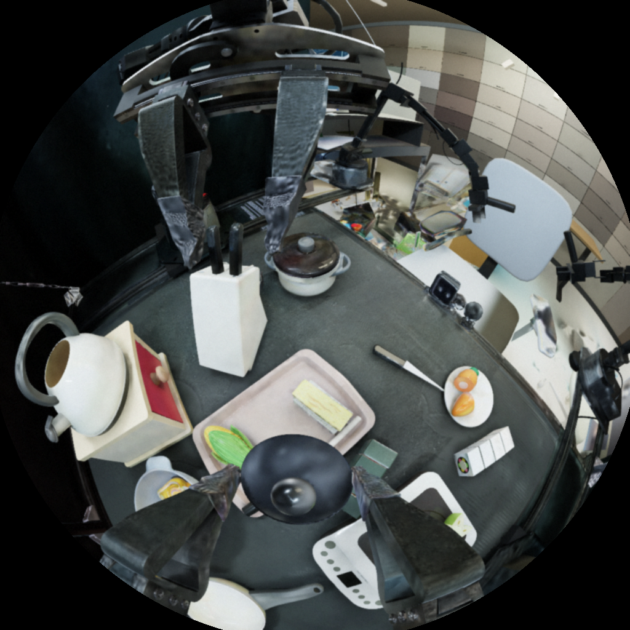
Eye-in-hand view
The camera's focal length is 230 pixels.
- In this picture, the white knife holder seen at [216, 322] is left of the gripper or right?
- left
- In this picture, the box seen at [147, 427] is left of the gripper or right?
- left
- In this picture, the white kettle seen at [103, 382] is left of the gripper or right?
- left
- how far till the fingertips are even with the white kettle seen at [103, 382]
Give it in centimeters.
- ~5 centimeters
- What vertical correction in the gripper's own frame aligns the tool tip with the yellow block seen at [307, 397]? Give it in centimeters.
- down: 6 centimeters
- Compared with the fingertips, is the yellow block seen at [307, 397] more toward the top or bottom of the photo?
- top
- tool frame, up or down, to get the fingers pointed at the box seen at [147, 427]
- down
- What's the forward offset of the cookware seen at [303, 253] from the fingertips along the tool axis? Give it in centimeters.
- ~29 centimeters
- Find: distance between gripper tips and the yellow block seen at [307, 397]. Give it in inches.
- ~7 inches
